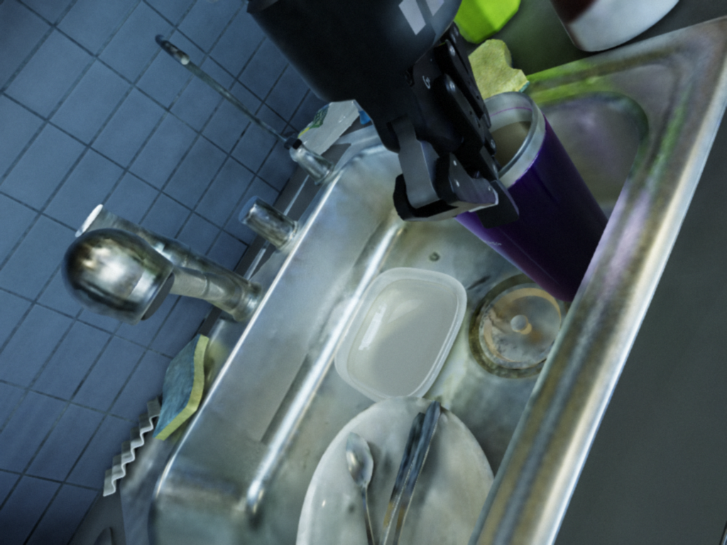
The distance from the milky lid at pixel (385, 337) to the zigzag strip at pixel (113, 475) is 386mm.
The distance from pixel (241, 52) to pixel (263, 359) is 441mm.
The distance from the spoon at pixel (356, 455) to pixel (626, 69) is 389mm.
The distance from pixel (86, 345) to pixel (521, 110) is 578mm.
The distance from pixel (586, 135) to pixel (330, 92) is 235mm.
